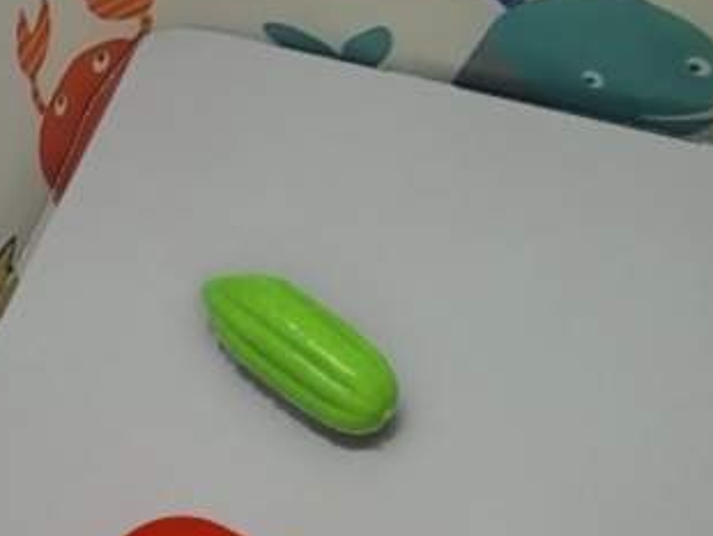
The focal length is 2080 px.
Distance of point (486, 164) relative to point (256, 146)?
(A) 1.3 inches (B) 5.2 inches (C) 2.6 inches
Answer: (B)
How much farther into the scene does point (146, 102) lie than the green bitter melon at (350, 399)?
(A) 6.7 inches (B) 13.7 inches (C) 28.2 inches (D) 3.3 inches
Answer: (A)
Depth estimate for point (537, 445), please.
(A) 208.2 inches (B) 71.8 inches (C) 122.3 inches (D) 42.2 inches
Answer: (D)
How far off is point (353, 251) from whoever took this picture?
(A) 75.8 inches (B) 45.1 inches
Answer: (B)
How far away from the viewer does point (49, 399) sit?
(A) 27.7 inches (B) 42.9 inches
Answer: (B)
